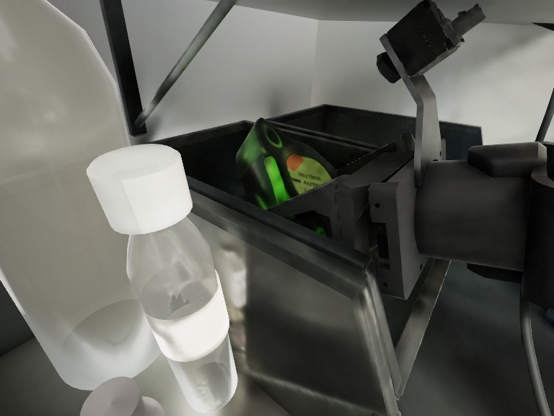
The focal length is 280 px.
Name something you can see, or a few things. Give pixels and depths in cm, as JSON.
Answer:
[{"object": "white capped clear bottle", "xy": [164, 263], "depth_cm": 10.9}]

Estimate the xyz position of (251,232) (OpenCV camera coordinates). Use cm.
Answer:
(-1.2, 1.2, 13.2)

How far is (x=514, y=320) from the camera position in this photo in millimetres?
246

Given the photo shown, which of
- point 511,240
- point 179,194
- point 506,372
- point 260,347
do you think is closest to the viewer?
point 179,194

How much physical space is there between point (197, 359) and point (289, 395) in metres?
0.065

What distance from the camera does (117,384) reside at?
0.296ft

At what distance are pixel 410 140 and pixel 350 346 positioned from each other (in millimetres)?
285

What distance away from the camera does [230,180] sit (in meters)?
0.327

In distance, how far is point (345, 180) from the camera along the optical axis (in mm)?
146

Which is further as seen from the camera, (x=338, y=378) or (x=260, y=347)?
(x=260, y=347)

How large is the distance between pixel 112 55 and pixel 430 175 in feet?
0.774

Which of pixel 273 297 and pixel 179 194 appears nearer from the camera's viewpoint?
pixel 179 194

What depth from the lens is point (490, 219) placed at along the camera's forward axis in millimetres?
129

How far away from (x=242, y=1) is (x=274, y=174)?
6.69 inches

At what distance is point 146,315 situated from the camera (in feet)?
0.409

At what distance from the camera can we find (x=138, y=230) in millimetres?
98

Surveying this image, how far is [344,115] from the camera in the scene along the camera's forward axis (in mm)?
411

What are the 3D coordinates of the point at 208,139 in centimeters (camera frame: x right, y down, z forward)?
(-6.8, -6.8, 28.1)
